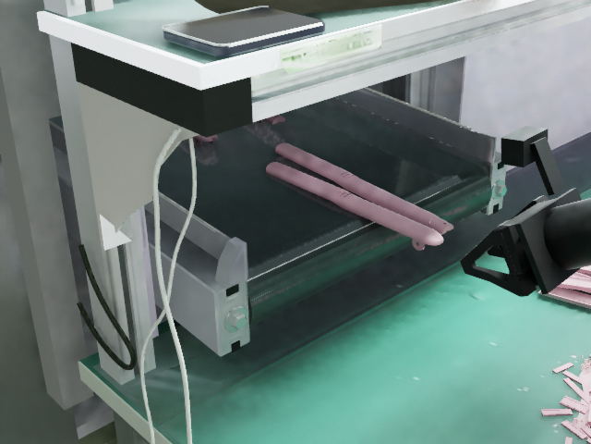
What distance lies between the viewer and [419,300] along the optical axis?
100.2 cm

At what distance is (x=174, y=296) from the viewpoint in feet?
2.898

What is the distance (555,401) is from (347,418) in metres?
0.215

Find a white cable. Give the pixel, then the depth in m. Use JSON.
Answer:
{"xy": [194, 193], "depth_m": 0.626}

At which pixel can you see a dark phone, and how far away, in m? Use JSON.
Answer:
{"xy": [223, 28], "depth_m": 0.601}

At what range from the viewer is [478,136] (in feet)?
3.617

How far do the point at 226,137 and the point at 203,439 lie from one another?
50.7 cm

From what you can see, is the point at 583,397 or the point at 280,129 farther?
the point at 280,129

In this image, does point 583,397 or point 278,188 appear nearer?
point 583,397

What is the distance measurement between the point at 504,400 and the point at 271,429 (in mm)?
241

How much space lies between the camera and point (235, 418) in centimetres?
81.3

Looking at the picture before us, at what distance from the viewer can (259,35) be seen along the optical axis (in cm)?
57.9

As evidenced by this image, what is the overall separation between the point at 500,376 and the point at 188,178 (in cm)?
46.0

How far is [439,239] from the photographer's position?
921 mm

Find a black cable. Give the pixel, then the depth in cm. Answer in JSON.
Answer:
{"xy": [90, 272], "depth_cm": 79.4}

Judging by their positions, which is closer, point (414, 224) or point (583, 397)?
point (583, 397)

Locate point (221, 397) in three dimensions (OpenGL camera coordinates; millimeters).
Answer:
(-77, -182, -843)

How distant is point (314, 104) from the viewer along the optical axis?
1.287 meters

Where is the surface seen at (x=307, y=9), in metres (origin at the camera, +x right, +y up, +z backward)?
(0.010, 0.178, -0.681)

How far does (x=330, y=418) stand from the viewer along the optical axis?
810 mm
